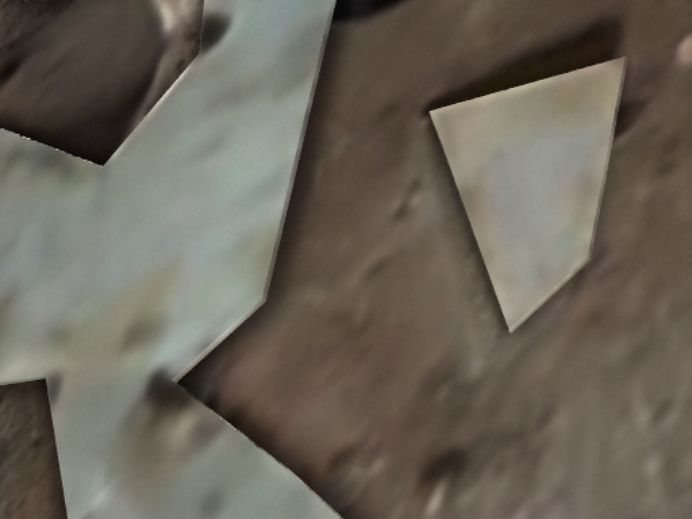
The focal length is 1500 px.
From the camera, how far is the spot at pixel column 104, row 343?
A. 24.0 inches
B. 35.8 inches
-> A
From the camera, how far is the spot at pixel column 320, row 222?
A. 23.7 inches
B. 33.7 inches
-> A
From the camera, how far is the spot at pixel column 97, row 303?
A. 5.9 inches
B. 24.5 inches
C. 12.1 inches
-> B
From the camera, how far is the spot at pixel column 435, row 110?
A. 23.4 inches
B. 11.1 inches
-> A
